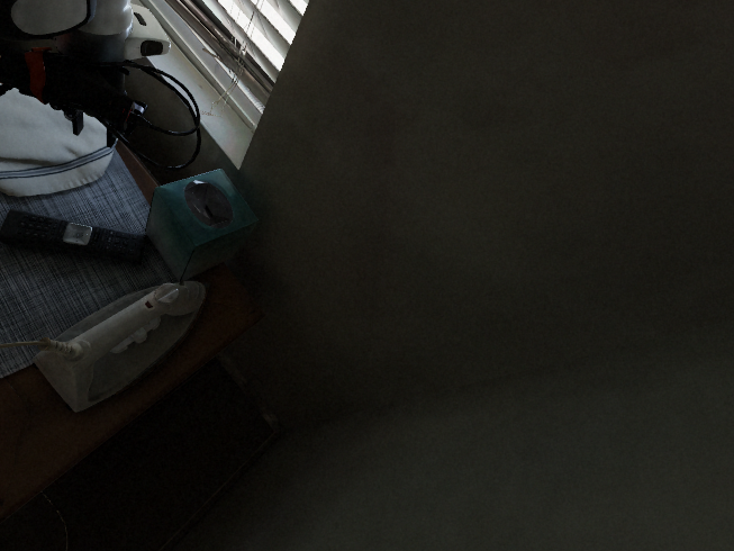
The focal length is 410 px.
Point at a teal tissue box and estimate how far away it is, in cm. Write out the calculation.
Location: (220, 217)
Opposite edges: (156, 248), (239, 192)
Apparent span = √((239 - 156)² + (248 - 192)²) = 100 px
Physical span ≈ 16.7 cm
Depth = focal length × physical span / apparent span = 410 × 16.7 / 100 = 68.5 cm
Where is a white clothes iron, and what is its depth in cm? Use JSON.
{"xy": [97, 372], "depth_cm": 52.1}
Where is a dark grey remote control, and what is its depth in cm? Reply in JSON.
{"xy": [56, 235], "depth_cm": 60.8}
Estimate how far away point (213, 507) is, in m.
1.027
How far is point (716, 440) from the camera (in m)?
0.258
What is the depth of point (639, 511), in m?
0.255
